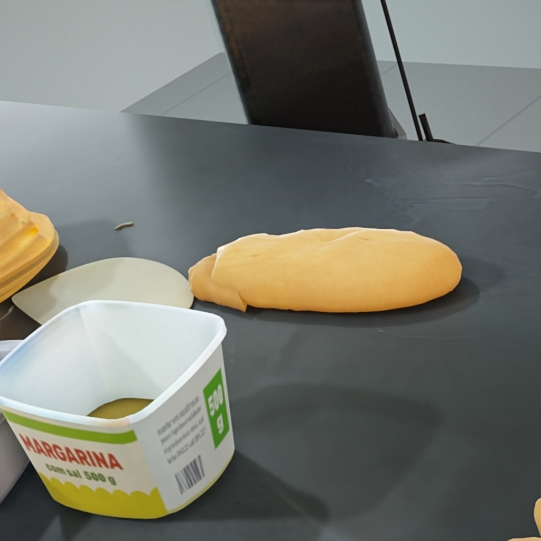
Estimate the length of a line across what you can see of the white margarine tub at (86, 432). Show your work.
Actual span ≈ 11.6 cm
Edge pixels: (117, 301), (117, 516)
Span in pixels = 516 − 301 = 215 px
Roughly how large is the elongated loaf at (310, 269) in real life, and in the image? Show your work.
Actual span ≈ 16.1 cm
Edge pixels: (212, 269), (461, 269)
Span in pixels = 461 − 212 = 249 px
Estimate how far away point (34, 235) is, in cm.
95.4
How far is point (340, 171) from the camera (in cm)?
98.8
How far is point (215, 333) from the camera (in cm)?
67.3
